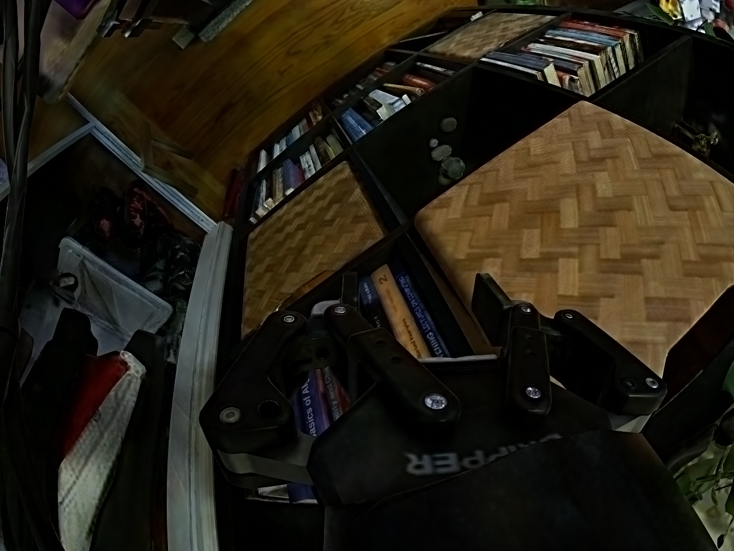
How much further away from here is the spot at (220, 66) than the spot at (464, 205)?
A: 47.7 centimeters
B: 68.2 centimeters
B
How much further away from here is the tan book @ (392, 303) than the spot at (728, 282)?
A: 272.5 centimeters
B: 125.0 centimeters
C: 26.3 centimeters
D: 57.4 centimeters
C
How much further away from here is the spot at (31, 437) than the spot at (493, 190)?
A: 4.3 centimeters
B: 6.8 centimeters
B
How much further away from here is the paperback @ (611, 66) than the spot at (651, 390)?
A: 36.9 centimeters
B: 77.9 centimeters
A
Looking at this photo, what's the depth of the spot at (346, 161)?
A: 48.2 centimeters
B: 33.4 centimeters
C: 23.2 centimeters
D: 69.4 centimeters
D
How far is the paperback @ (611, 66) from the tan book @ (392, 303)?
A: 64.9 centimeters
B: 38.4 centimeters
A
